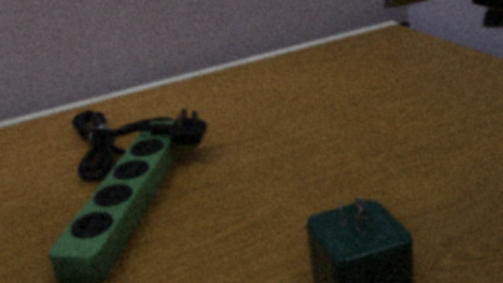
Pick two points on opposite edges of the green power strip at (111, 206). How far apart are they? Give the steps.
Physical size ≈ 5.1 cm
Endpoints: (92, 193), (137, 225)
Apparent size = √((137 - 92)² + (225 - 193)²) = 55 px
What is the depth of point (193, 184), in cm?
58.3
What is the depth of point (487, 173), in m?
0.53
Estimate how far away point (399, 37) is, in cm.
90.7
